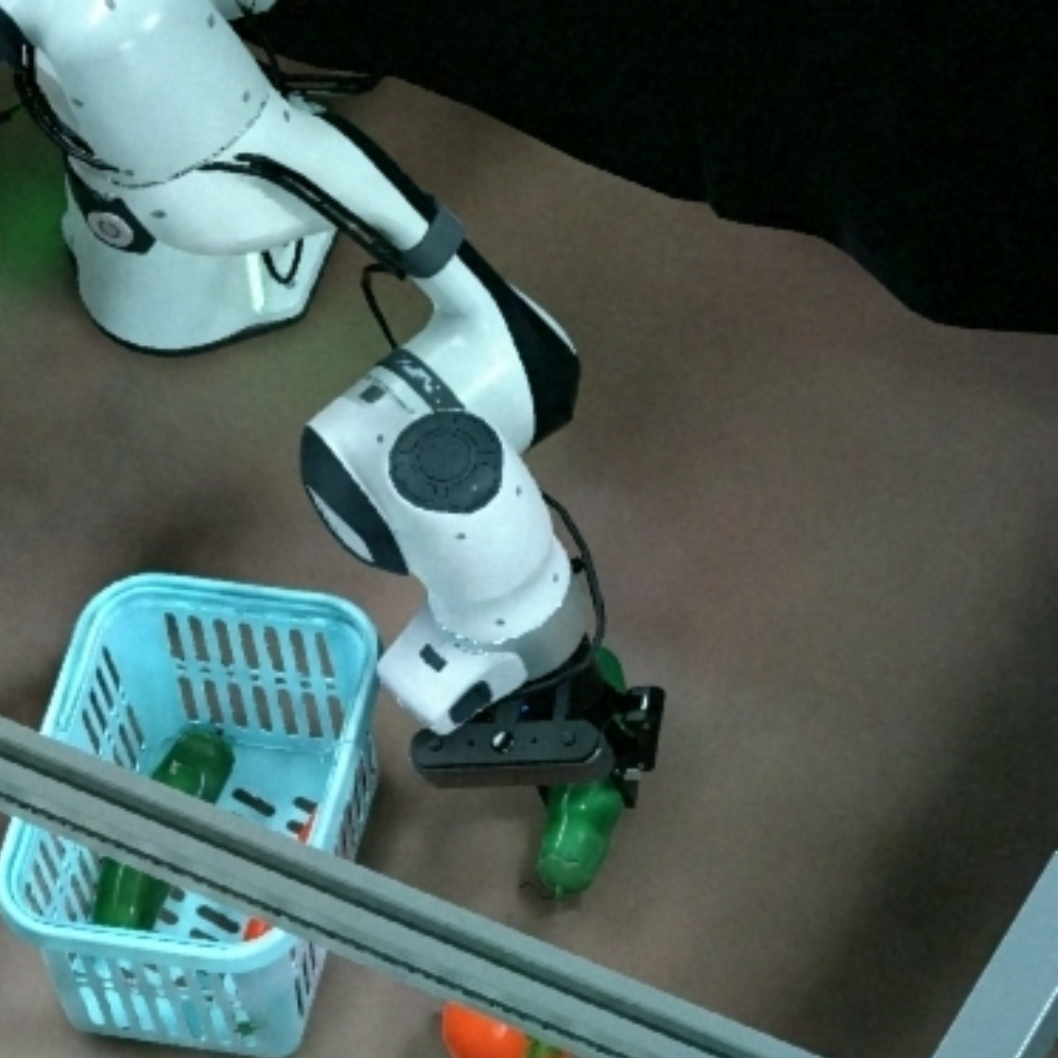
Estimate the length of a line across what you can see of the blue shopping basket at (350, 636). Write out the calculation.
Real size ≈ 20.8 cm
Edge pixels: (71, 638), (373, 739)
Size in the image = √((373 − 71)² + (739 − 638)²) = 318 px
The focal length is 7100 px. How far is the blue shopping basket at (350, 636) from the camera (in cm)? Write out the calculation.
Distance = focal length × real size ÷ size in the image = 7100 × 20.8 ÷ 318 = 464.4 cm
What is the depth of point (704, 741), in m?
4.515
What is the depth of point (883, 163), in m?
4.589
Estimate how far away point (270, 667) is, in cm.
450.2
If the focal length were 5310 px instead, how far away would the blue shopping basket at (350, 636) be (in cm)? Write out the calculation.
Distance = focal length × real size ÷ size in the image = 5310 × 20.8 ÷ 318 = 347.3 cm
